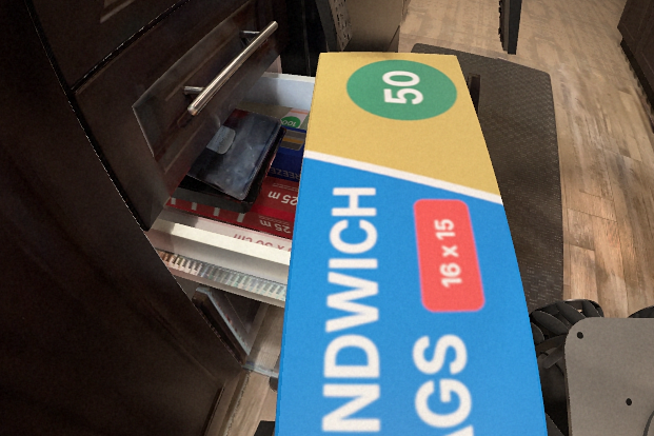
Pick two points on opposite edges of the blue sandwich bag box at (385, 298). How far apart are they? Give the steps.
True size ≈ 6.3 cm
Edge pixels: (285, 298), (525, 298)
Size in pixels = 525 - 285 = 240 px
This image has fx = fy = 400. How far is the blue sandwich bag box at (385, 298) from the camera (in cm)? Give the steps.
Depth = focal length × true size / size in pixels = 400 × 6.3 / 240 = 10.5 cm
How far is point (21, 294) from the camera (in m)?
0.22
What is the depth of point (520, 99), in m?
1.41
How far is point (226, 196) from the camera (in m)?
0.48
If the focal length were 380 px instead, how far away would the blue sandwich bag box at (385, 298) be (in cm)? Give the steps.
Depth = focal length × true size / size in pixels = 380 × 6.3 / 240 = 10.0 cm
